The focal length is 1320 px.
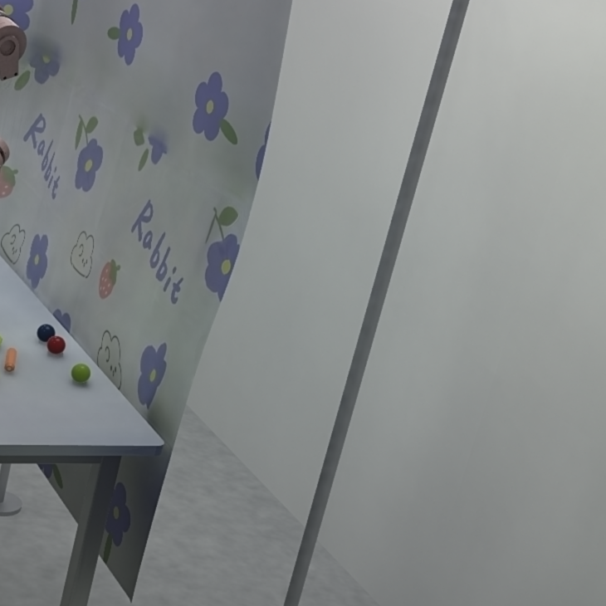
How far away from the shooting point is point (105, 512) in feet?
7.154

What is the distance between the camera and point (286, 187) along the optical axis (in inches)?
152.51

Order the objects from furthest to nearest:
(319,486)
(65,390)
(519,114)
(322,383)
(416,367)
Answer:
(322,383) > (416,367) > (519,114) > (65,390) > (319,486)

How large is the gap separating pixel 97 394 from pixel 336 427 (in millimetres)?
447

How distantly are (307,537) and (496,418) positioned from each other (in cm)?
101.8

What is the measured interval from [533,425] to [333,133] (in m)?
1.137

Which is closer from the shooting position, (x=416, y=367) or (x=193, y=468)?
(x=416, y=367)

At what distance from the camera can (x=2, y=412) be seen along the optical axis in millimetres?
2088

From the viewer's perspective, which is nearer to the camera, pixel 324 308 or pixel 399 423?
pixel 399 423

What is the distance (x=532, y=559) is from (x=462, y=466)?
1.006ft

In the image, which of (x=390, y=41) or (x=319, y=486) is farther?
(x=390, y=41)

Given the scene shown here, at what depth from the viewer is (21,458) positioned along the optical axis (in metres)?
2.066

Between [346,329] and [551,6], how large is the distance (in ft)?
3.430

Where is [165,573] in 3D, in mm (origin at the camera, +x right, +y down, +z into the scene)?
(-337, 664, 3243)

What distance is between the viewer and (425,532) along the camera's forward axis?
3229 millimetres

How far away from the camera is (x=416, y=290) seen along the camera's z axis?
3320 mm

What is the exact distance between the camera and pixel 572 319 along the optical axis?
9.357 ft

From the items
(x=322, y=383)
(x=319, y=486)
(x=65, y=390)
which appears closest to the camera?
(x=319, y=486)

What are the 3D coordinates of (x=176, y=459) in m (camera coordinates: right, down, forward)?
(-0.373, 0.461, 3.890)

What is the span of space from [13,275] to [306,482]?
1.249 m

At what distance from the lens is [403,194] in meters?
1.964

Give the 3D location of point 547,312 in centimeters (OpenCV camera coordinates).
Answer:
(53.6, 2.1, 291.8)

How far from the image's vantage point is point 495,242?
3079 millimetres
